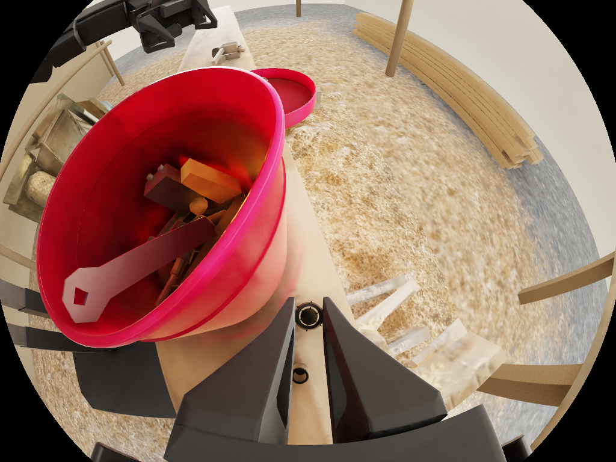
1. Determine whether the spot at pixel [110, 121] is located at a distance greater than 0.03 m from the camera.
Yes
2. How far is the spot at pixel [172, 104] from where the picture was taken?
About 0.085 m.
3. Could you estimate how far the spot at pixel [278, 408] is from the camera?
0.069 m from the camera.
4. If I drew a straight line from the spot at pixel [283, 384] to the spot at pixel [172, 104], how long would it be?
approx 0.145 m
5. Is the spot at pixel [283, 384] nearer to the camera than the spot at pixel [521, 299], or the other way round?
Closer: the spot at pixel [283, 384]
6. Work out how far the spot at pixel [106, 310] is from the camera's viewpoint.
The depth is 0.060 m.
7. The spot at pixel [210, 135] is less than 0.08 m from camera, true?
No
